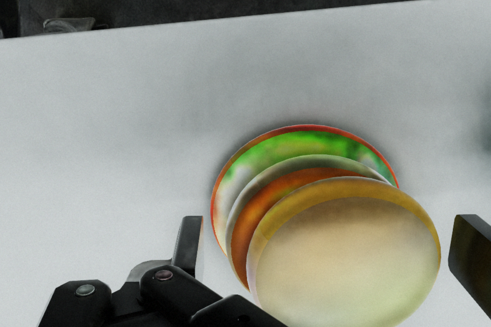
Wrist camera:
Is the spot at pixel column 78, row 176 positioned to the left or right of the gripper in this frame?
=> Left, as far as I can tell.
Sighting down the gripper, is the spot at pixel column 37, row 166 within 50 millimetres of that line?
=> No
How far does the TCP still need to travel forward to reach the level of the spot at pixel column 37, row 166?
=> Close to 14 millimetres.
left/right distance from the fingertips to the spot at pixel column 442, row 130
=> Close to 47 millimetres right.
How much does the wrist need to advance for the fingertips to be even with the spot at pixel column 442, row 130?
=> Something like 15 millimetres.
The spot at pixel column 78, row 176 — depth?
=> About 182 millimetres from the camera.
